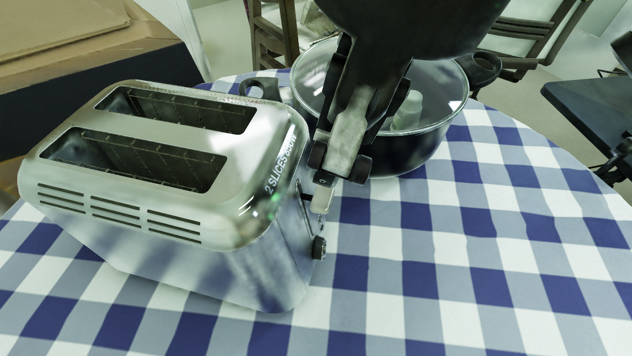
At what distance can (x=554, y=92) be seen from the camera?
55.5 cm

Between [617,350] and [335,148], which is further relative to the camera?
[617,350]

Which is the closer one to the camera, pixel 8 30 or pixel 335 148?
pixel 335 148

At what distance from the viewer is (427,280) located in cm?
34.0

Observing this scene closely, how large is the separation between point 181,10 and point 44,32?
541mm

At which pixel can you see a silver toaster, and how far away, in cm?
[227, 230], 18.3 cm

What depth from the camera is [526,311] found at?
0.318 meters

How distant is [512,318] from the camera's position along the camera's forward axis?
314 millimetres

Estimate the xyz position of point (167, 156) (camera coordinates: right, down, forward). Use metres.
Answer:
(-0.123, -0.018, 0.240)

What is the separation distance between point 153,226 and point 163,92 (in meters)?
0.137

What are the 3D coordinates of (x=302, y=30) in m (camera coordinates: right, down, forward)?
(-0.054, -0.590, 1.161)

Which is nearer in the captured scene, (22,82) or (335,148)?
(335,148)

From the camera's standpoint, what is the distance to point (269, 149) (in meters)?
0.216

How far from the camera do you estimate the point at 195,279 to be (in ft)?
0.874

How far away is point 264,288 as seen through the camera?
9.59 inches

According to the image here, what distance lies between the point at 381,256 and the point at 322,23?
0.905m

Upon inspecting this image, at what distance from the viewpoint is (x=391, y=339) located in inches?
11.93

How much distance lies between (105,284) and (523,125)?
2.176 ft
